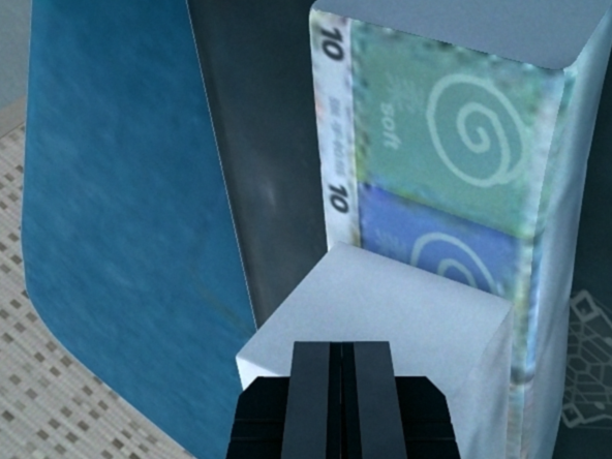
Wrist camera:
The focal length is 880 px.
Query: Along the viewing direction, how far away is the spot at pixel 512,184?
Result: 22.3 centimetres
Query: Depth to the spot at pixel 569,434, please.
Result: 33.9 centimetres
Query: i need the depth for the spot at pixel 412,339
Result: 24.1 centimetres
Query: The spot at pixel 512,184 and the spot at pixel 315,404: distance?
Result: 13.0 centimetres
